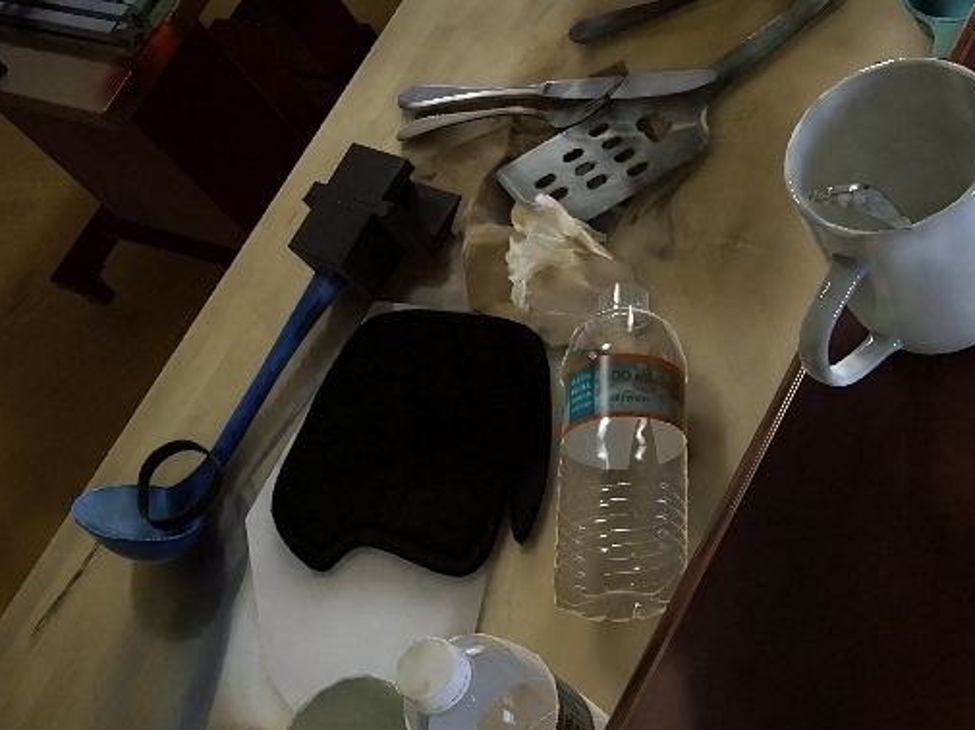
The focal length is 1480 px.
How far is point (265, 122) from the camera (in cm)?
210.7
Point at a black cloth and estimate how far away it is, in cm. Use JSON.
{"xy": [387, 449], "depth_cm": 90.1}
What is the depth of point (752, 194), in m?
0.899
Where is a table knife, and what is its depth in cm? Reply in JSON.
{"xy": [421, 101], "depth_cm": 103.7}
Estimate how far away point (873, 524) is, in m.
0.587
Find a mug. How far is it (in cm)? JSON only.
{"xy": [933, 168], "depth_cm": 61.0}
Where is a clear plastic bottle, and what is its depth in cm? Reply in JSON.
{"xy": [611, 425], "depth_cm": 78.2}
